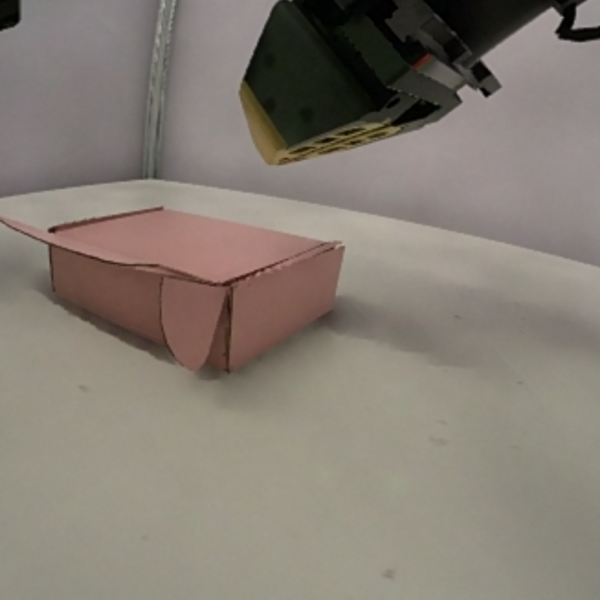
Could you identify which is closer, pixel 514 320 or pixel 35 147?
pixel 514 320

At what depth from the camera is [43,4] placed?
56.1 cm

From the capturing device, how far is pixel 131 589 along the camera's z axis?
0.275ft

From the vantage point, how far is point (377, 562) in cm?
9.8

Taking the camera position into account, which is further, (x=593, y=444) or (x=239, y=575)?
(x=593, y=444)

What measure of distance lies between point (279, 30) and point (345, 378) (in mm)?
146

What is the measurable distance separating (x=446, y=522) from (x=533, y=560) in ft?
0.10

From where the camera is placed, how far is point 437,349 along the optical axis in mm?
222

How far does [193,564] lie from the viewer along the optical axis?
9.5cm

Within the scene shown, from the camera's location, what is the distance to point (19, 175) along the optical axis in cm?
65.8

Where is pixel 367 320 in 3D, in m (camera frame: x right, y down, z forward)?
(0.040, 0.012, 0.253)

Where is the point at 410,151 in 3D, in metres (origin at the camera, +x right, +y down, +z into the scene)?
(0.165, -0.228, 0.617)

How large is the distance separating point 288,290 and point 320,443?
0.08 metres

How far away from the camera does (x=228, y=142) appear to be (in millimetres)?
794

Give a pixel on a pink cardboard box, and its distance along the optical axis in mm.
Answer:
(197, 265), 189 mm

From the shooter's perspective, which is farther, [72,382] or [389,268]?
[389,268]

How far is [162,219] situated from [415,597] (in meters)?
0.26

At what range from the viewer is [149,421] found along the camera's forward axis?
149 millimetres
